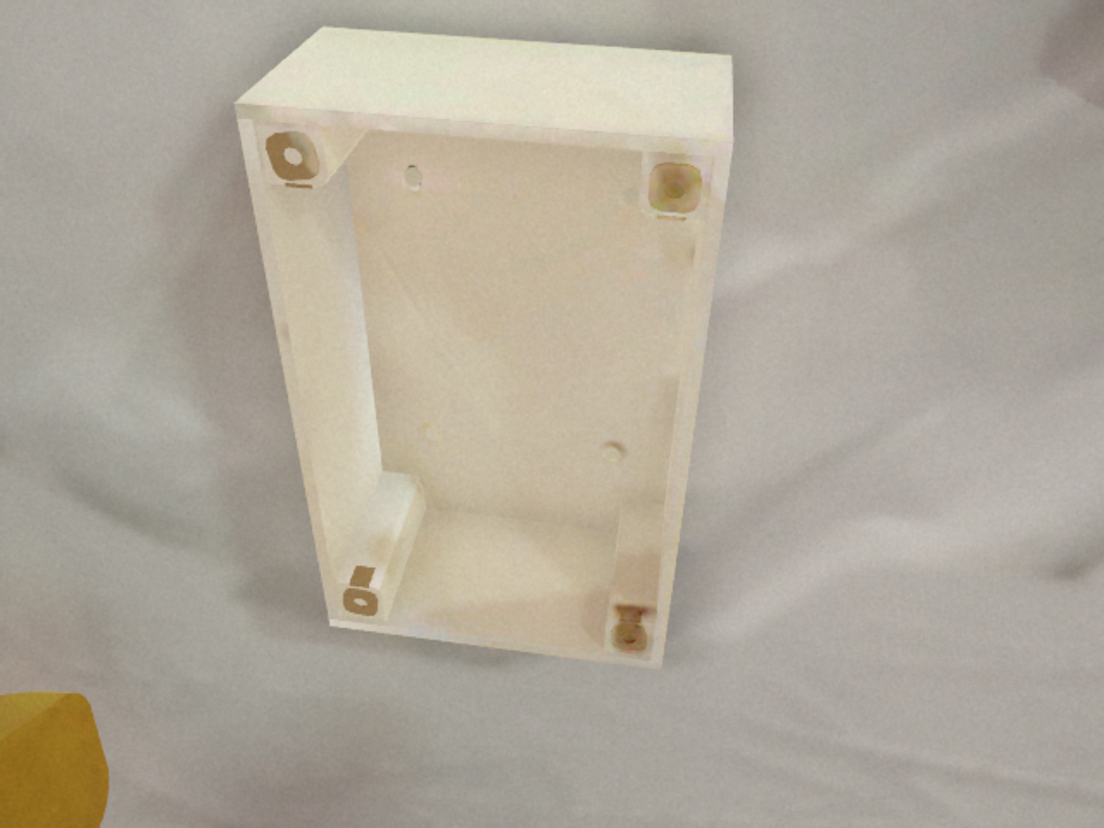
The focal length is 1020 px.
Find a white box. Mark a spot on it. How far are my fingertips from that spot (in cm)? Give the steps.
Where the fingertips would meet: at (595, 756), depth ≈ 9.3 cm
White box: at (454, 321), depth ≈ 19.8 cm
Ahead = object depth - fingertip depth = 19.8 - 9.3 = 10.5 cm
Right of the fingertips ≈ -2.3 cm
Down from the fingertips ≈ -4.9 cm
Total distance = √(ahead² + right² + down²) = √(10.5² + (-2.3)² + (-4.9)²) = 11.8 cm
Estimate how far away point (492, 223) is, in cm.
18.3
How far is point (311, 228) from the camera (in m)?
0.167
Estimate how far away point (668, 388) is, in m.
0.200
